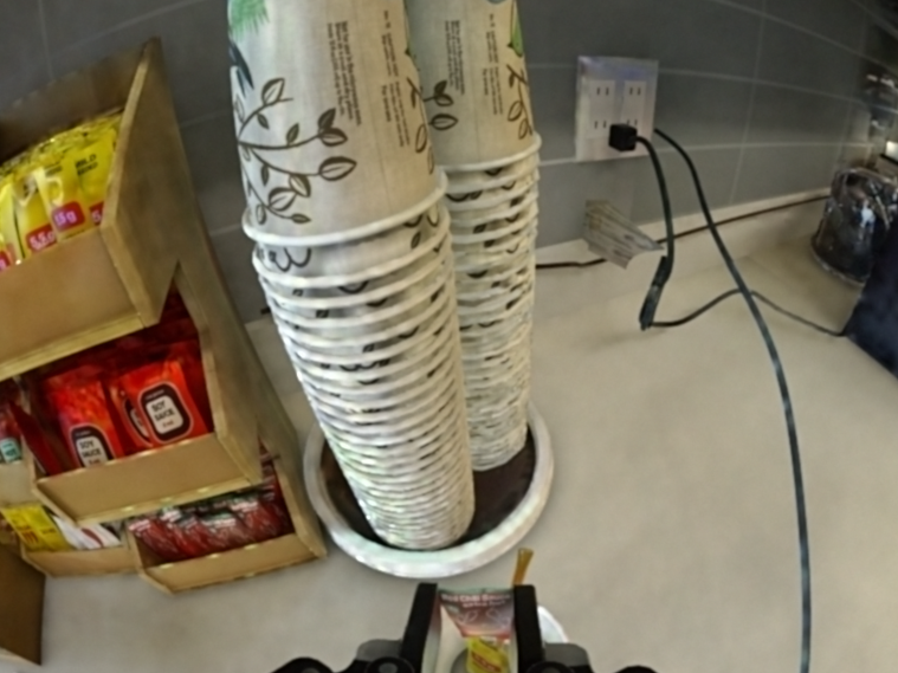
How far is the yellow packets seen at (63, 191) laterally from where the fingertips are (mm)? 196 millimeters left
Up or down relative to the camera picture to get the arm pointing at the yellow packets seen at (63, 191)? Up
